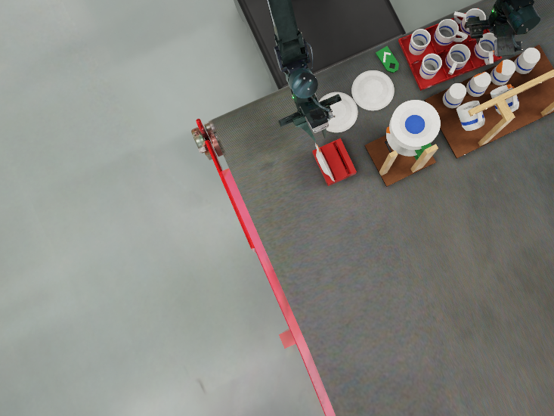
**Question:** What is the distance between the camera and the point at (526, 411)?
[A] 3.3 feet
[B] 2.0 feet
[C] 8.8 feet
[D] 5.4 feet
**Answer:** [D]

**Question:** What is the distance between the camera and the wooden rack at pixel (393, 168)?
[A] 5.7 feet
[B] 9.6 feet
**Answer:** [A]

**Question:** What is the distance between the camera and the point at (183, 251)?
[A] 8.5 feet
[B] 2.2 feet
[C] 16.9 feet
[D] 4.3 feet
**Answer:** [A]

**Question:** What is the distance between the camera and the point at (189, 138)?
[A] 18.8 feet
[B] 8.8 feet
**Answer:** [B]

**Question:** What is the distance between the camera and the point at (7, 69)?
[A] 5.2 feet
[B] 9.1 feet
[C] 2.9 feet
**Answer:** [B]

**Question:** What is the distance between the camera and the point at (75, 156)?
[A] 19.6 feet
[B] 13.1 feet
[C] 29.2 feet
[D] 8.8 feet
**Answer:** [D]

